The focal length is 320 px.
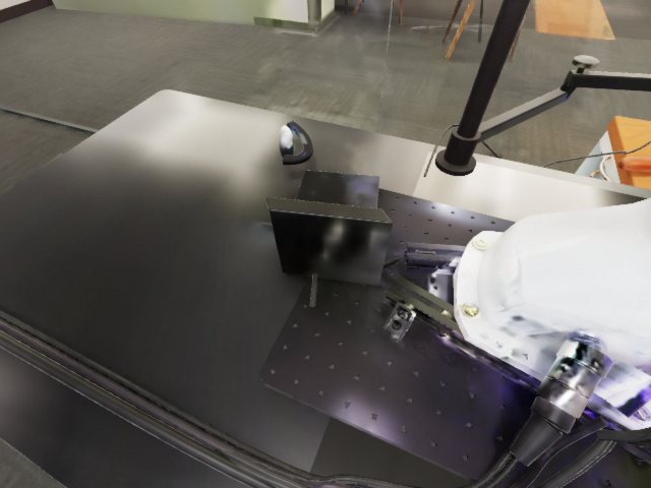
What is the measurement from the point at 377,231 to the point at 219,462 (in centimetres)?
23.8

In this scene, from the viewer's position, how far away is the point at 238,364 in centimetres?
32.3

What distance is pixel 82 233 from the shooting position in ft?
1.434

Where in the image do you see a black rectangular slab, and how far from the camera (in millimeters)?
[353,242], 311 millimeters

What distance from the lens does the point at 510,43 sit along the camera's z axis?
0.377 meters

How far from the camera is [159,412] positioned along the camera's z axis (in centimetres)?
28.4

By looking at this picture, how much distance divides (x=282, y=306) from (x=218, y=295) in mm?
79

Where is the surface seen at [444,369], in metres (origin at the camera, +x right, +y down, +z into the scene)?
(0.112, 0.120, 0.308)

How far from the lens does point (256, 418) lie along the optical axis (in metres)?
0.292

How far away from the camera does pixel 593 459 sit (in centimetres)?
20.5

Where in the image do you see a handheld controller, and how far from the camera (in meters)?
[284, 136], 0.503 meters

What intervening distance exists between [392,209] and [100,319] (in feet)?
1.253

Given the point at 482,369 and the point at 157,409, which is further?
the point at 482,369

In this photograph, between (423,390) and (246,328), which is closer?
(423,390)

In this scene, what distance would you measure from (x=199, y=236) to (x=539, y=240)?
0.385 meters

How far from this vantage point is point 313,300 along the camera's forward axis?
34.3cm

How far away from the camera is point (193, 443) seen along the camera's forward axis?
0.882ft

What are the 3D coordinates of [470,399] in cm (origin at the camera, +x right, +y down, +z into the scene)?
(13.0, 14.0, 29.1)

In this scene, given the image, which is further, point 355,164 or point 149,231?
point 355,164
